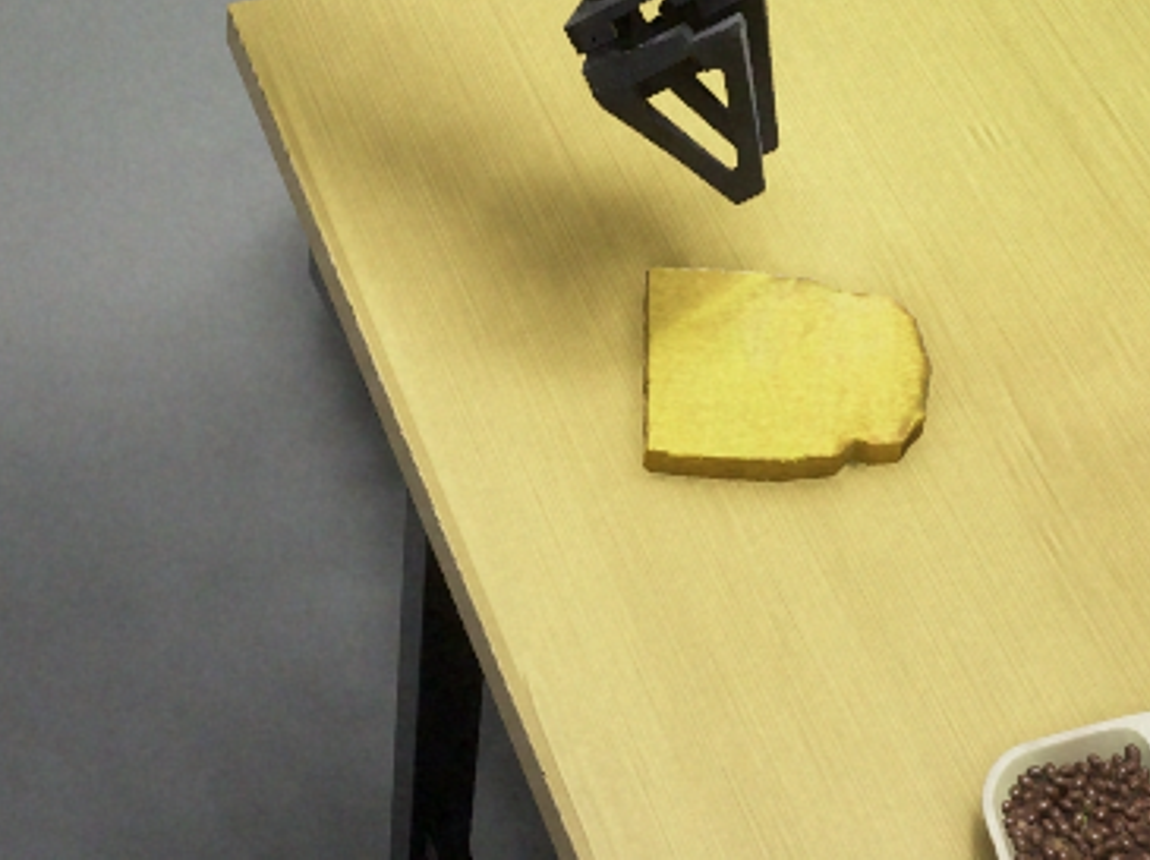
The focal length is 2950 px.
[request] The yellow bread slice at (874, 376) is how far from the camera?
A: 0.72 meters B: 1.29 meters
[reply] B
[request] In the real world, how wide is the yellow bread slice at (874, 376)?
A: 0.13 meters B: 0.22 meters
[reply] A
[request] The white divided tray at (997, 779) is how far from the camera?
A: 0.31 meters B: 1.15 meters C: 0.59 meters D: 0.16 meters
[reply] B
